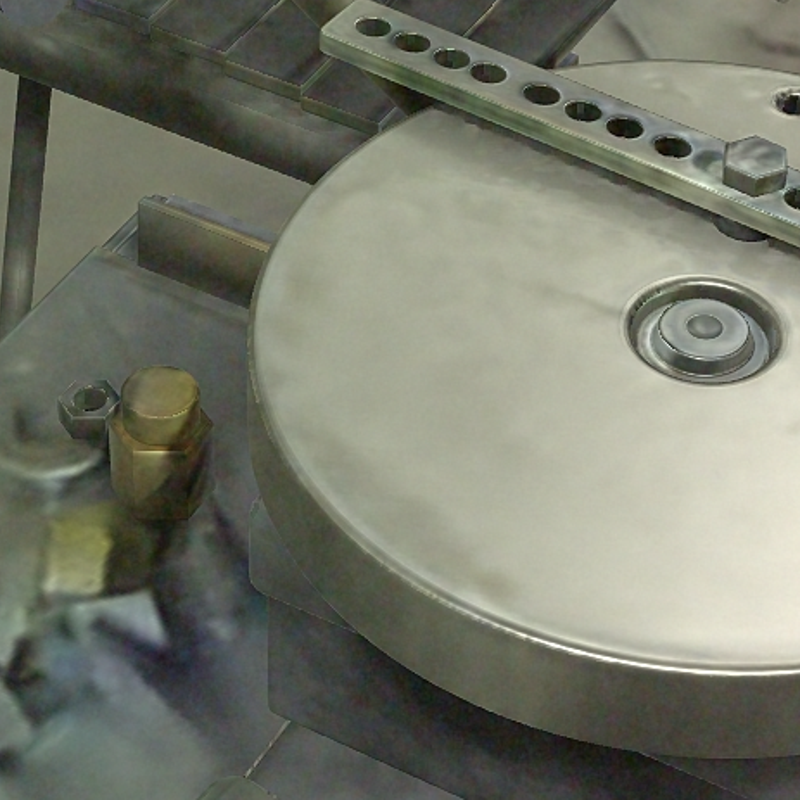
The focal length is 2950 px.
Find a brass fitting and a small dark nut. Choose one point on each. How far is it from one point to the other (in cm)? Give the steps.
Brass fitting: pixel (159, 432), depth ≈ 77.2 cm
Small dark nut: pixel (94, 391), depth ≈ 81.8 cm
Offset in the image plane ≈ 2.6 cm
Depth offset = 81.8 - 77.2 = 4.6 cm
Straight-line distance = √(offset in the image plane² + depth offset²) = √(2.6² + 4.6²) = 5.3 cm
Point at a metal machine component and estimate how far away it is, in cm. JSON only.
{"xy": [565, 101], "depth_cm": 67.3}
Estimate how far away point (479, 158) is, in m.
0.676
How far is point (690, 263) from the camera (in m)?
0.651
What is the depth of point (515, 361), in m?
0.625
